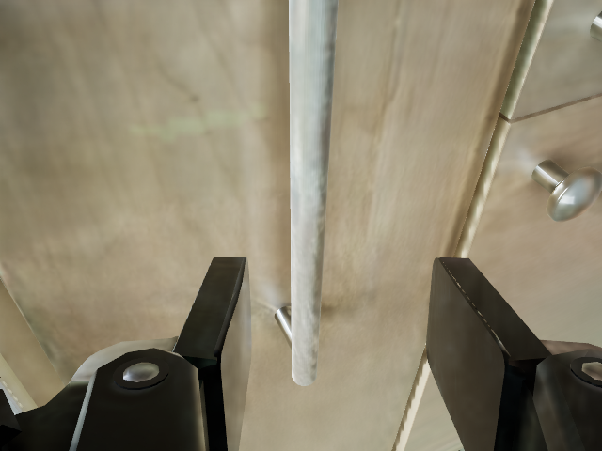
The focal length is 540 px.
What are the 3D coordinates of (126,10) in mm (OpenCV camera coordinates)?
(-43, -53, 134)

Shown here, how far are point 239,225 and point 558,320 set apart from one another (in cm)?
31.6

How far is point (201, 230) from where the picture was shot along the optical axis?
195 millimetres

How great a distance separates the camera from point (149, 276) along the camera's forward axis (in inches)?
7.84

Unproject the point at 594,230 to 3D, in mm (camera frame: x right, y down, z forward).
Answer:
(182, 3, 337)

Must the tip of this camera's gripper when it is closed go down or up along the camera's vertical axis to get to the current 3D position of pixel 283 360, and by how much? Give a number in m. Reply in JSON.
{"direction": "down", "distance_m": 0.055}

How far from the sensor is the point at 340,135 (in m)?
0.193

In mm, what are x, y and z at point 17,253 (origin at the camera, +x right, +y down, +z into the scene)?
(-88, 9, 168)

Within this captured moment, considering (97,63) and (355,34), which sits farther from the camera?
(355,34)

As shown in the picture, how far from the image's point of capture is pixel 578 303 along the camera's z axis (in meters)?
0.409

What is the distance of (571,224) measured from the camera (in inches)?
12.46

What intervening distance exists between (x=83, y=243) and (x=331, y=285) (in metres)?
0.118

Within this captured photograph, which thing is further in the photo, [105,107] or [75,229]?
[75,229]

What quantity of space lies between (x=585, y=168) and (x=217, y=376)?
0.742ft

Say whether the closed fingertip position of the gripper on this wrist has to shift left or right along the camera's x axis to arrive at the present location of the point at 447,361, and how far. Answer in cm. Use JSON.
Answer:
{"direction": "right", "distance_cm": 1.7}

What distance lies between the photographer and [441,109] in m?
0.206

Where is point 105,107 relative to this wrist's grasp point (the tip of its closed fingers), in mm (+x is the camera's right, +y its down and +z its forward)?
(-61, -47, 44)

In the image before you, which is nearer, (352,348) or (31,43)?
(31,43)

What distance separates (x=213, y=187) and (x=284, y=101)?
3.8 cm

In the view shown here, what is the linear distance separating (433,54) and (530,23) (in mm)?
48

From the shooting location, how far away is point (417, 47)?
181 millimetres

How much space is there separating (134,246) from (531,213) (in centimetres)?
20.6

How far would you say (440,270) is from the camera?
0.095 meters

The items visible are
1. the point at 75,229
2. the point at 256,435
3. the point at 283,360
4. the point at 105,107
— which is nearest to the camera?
the point at 105,107

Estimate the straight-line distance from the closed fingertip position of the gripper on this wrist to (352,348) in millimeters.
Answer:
209

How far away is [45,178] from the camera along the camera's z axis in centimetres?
15.5

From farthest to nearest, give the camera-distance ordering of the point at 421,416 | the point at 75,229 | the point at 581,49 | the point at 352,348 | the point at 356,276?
the point at 421,416 > the point at 352,348 > the point at 356,276 > the point at 581,49 > the point at 75,229
